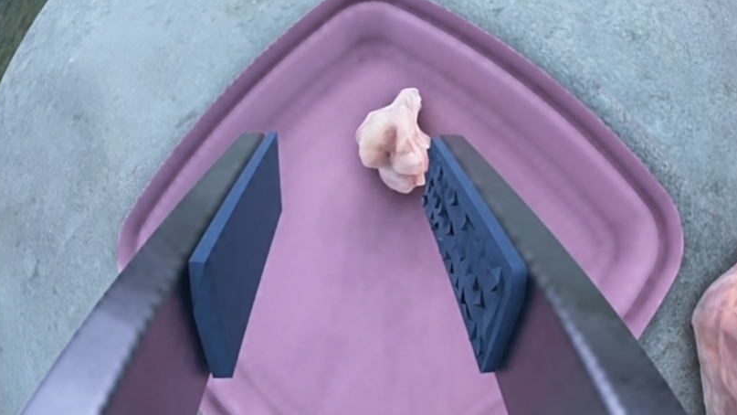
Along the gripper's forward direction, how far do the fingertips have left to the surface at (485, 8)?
The surface at (485, 8): 8.7 centimetres.
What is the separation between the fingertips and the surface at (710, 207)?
roughly 14.4 centimetres
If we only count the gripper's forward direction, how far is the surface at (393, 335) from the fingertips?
About 1.4 centimetres.
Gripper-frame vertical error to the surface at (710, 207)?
Move 1.7 centimetres down.
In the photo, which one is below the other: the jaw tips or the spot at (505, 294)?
The spot at (505, 294) appears below the jaw tips in the photo.
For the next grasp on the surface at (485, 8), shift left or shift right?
right
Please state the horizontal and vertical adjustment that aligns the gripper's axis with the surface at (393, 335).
You'd move 1.5 centimetres right and 6.6 centimetres down.
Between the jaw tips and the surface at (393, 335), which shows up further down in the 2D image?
In the 2D image, the surface at (393, 335) appears further down.
